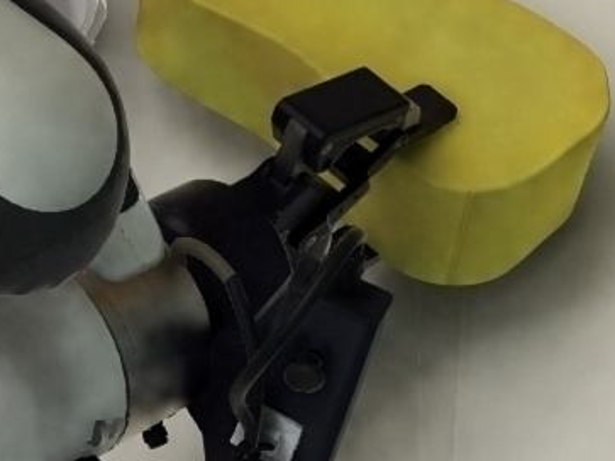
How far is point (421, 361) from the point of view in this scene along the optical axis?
45.45 inches

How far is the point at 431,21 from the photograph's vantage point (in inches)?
44.85

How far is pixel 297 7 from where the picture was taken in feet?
3.72

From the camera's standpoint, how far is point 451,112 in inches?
43.25

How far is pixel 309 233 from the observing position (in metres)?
1.05

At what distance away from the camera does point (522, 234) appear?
1123 mm

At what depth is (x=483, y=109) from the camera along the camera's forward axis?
1109 mm

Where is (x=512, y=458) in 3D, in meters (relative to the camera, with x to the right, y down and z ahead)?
(0.092, 0.102, 1.129)

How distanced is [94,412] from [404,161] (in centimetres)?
20.5

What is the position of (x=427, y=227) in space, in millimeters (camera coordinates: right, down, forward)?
(52, -1, 1103)

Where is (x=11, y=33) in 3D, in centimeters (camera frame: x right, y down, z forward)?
(-9.8, -6.5, 84.9)

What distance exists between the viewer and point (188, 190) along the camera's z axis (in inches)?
40.55

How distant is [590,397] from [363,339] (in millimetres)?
230

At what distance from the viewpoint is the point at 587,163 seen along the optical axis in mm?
1136
